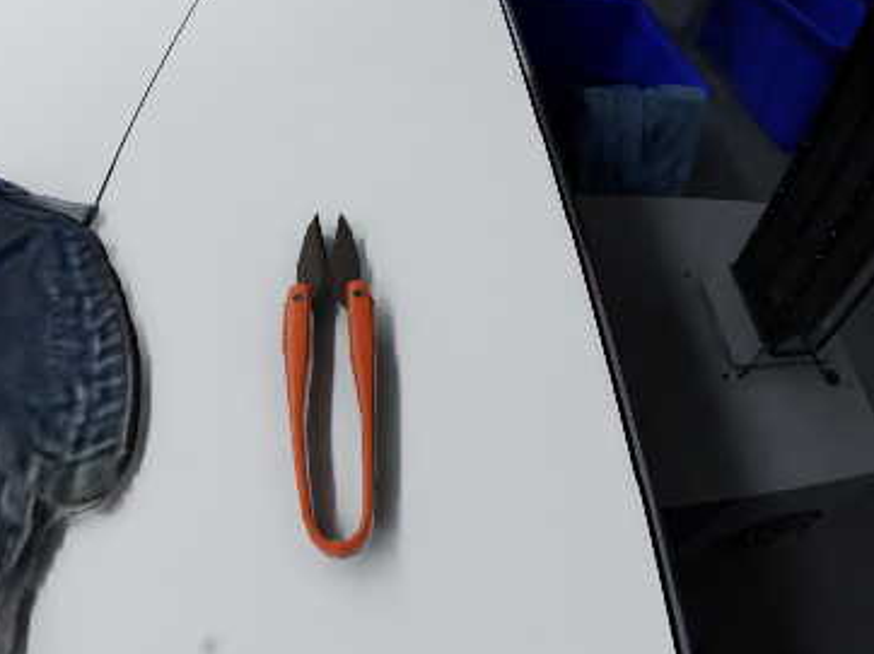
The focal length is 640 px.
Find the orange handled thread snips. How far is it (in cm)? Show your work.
Position in the image: (298, 346)
Edge pixels: (287, 386), (376, 386)
Span in pixels = 376 - 287 = 89 px
Actual span ≈ 2.2 cm
Depth = focal length * actual span / span in pixels = 640 * 2.2 / 89 = 15.8 cm
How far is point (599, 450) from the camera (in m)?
0.160
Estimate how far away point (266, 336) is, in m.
0.169
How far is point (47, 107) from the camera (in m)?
0.223
